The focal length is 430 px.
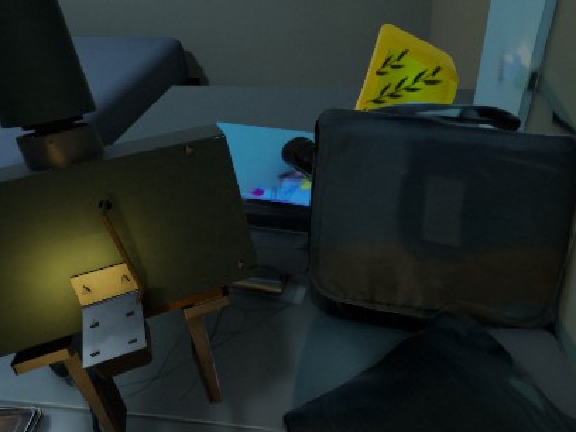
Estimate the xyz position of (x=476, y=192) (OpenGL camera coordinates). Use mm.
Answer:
(178, 22, -389)

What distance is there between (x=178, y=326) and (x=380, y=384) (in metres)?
0.23

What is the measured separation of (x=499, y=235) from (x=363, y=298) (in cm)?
14.9

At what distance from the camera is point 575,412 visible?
0.35m

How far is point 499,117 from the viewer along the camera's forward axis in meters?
0.40

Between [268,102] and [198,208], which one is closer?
[198,208]

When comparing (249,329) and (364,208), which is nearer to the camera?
(364,208)

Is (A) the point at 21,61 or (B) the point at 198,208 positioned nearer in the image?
(A) the point at 21,61

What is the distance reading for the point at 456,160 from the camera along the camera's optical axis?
395 mm

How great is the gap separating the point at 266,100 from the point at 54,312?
734 mm

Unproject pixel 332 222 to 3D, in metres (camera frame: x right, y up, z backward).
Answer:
(0.046, -0.006, -0.439)

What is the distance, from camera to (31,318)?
232mm

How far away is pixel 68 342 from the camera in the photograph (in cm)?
24.9

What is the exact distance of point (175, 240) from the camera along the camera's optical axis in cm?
23.7

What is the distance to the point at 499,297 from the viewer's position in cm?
41.1

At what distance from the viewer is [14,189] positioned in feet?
0.70
